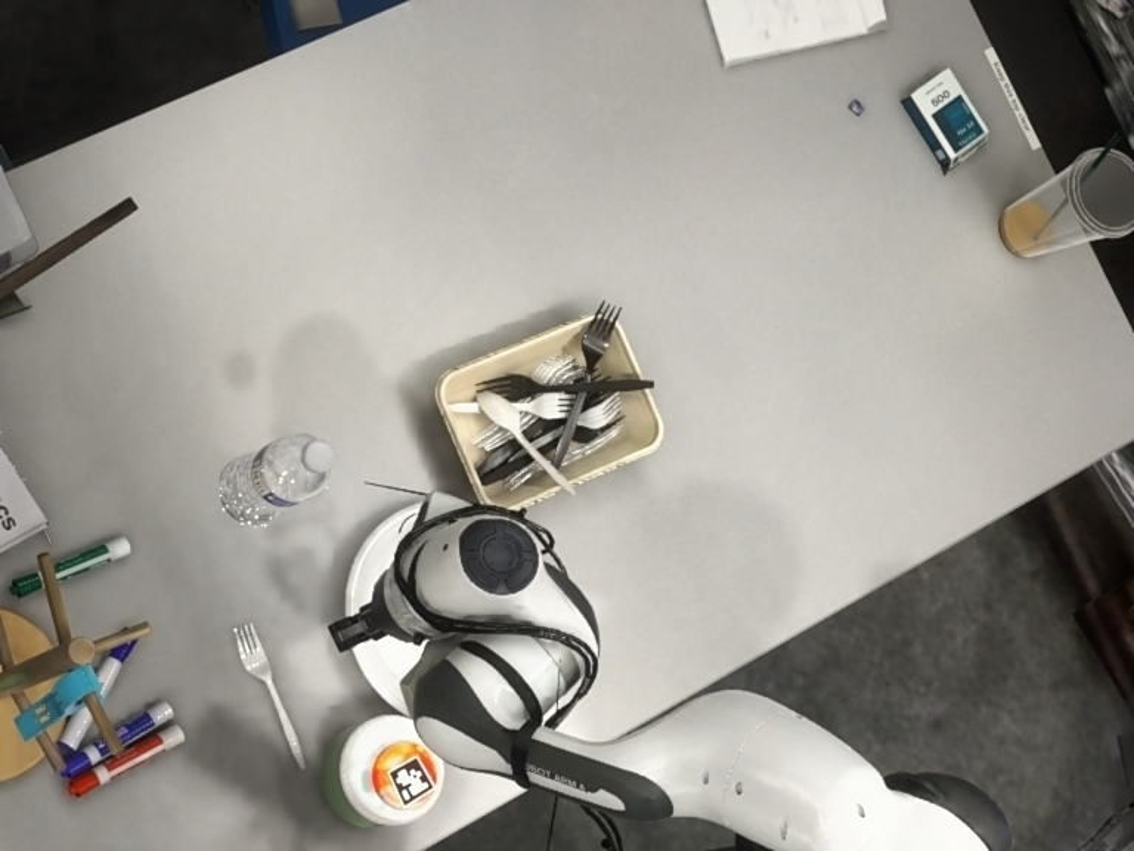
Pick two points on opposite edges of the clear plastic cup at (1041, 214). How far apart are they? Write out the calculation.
Actual size ≈ 6.8 cm
Edges: (1031, 192), (1057, 249)
Apparent size = √((1057 - 1031)² + (249 - 192)²) = 63 px
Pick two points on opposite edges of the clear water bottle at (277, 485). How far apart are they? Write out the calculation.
Actual size ≈ 6.4 cm
Edges: (256, 450), (290, 506)
Apparent size = √((290 - 256)² + (506 - 450)²) = 66 px
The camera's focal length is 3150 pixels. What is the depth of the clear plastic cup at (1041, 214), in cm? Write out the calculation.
Distance = focal length × actual size / apparent size = 3150 × 6.8 / 63 = 340.0 cm
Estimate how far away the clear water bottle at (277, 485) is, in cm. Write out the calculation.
Distance = focal length × actual size / apparent size = 3150 × 6.4 / 66 = 305.5 cm
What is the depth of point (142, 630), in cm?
270.0
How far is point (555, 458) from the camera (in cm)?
316.0
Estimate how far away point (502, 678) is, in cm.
267.7
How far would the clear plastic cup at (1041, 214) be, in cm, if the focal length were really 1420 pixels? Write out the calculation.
Distance = focal length × actual size / apparent size = 1420 × 6.8 / 63 = 153.3 cm
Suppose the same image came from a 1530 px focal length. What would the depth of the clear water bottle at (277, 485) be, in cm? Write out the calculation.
Distance = focal length × actual size / apparent size = 1530 × 6.4 / 66 = 148.4 cm
